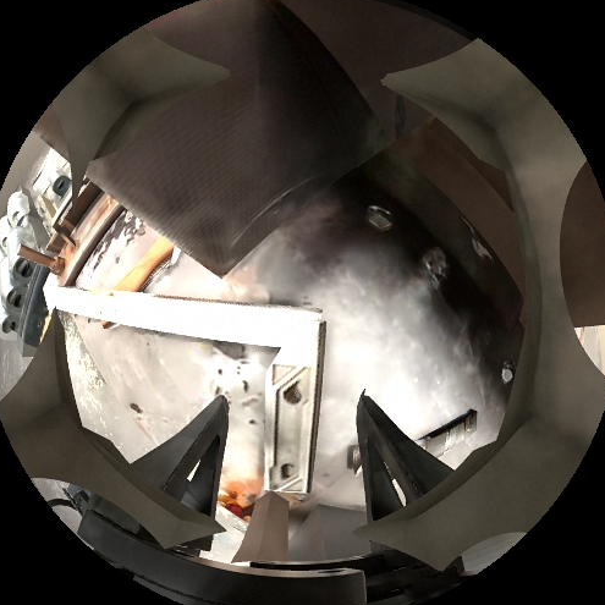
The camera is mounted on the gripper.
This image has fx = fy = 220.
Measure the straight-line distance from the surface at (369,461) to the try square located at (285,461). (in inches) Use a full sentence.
The actual distance between the surface at (369,461) and the try square located at (285,461) is close to 3.0 in.

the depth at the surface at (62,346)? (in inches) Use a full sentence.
The z-distance from the camera to the surface at (62,346) is 0.3 in.

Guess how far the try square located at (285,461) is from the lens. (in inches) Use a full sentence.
Looking through the camera, the try square located at (285,461) is about 5.0 in away.

